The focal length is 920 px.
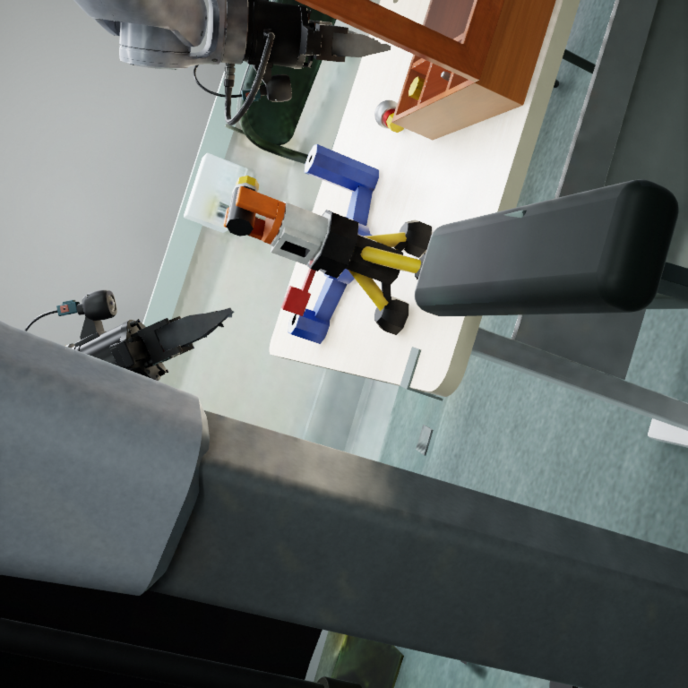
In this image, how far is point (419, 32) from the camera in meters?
0.767

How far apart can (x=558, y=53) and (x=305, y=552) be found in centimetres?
47.8

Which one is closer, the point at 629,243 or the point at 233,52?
the point at 629,243

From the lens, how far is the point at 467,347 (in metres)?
0.792

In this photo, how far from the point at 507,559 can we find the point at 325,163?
0.547 meters

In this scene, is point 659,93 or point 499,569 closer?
point 499,569

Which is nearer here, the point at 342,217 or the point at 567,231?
the point at 567,231

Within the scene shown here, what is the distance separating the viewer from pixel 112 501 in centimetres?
64.6

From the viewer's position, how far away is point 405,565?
2.402ft

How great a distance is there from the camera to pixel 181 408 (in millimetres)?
689

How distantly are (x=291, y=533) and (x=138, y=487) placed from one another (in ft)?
0.408

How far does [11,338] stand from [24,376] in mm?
48

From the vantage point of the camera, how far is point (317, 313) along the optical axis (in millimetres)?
1115

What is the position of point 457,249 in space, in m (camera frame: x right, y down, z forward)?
(0.081, -0.068, 0.660)

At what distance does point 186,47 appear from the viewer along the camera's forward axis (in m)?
1.004

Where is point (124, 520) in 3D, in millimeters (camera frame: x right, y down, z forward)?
(-156, 125, 654)

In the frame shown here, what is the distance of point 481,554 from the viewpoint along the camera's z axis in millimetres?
744
